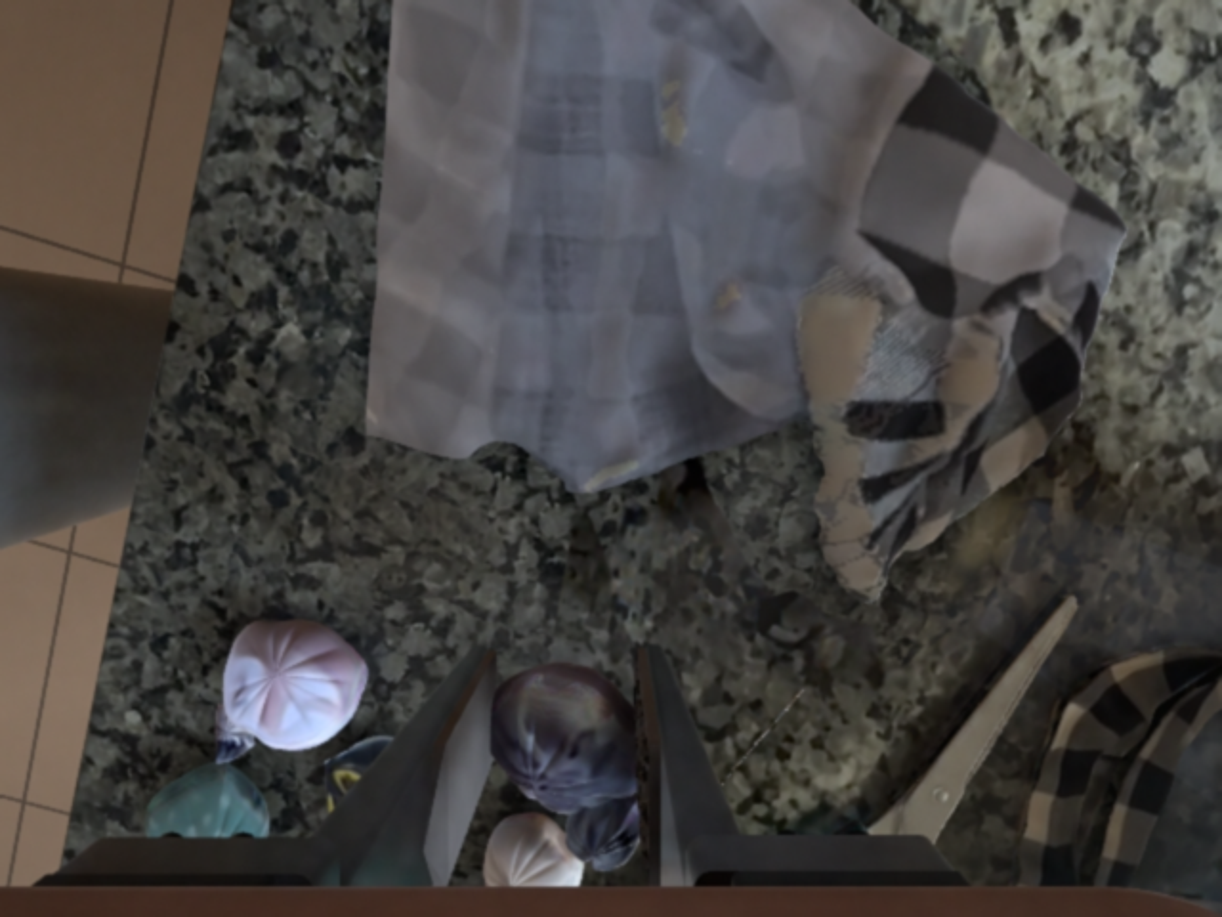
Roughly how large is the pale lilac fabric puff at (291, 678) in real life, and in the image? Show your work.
Physical size ≈ 3.7 cm
Edges: (291, 621), (291, 750)
Size in the image = 750 - 621 = 129 px
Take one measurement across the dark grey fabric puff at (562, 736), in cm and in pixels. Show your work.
Physical size ≈ 4.1 cm
Edges: (560, 662), (567, 848)
Size in the image = √((567 - 560)² + (848 - 662)²) = 186 px
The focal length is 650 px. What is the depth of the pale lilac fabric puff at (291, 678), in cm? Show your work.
Distance from the camera = focal length × physical size / size in the image = 650 × 3.7 / 129 = 18.6 cm
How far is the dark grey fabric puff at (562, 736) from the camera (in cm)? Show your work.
Distance from the camera = focal length × physical size / size in the image = 650 × 4.1 / 186 = 14.3 cm
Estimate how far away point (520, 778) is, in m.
0.139
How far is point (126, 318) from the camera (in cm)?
44.2
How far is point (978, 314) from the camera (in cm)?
18.6
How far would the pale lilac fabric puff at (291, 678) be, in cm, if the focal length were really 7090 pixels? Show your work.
Distance from the camera = focal length × physical size / size in the image = 7090 × 3.7 / 129 = 203.4 cm
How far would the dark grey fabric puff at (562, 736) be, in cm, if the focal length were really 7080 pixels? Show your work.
Distance from the camera = focal length × physical size / size in the image = 7080 × 4.1 / 186 = 156.1 cm
